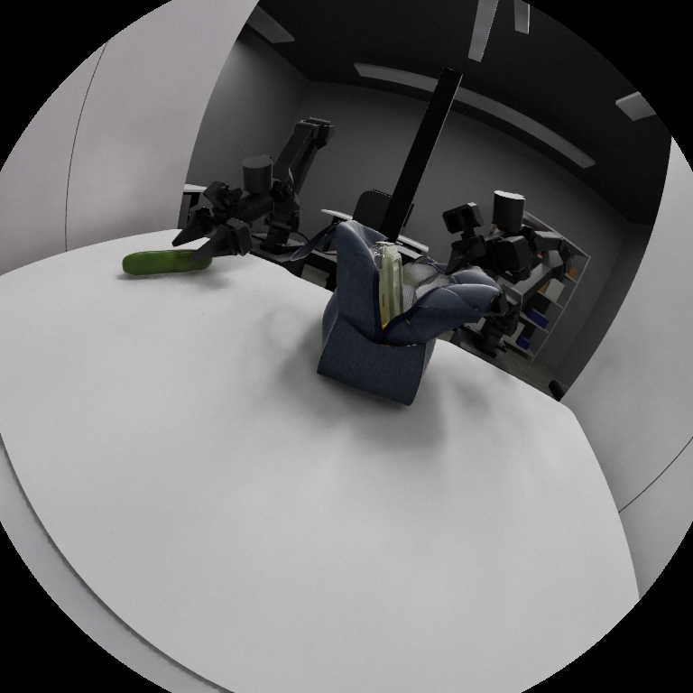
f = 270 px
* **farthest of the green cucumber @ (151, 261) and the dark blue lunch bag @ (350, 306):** the green cucumber
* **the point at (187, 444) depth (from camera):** 6.9 inches
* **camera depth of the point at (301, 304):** 17.8 inches
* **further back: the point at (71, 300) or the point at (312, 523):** the point at (71, 300)
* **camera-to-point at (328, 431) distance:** 9.5 inches
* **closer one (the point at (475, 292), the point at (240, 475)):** the point at (240, 475)
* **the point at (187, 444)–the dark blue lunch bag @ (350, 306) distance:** 7.5 inches
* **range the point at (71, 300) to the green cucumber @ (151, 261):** 5.9 inches
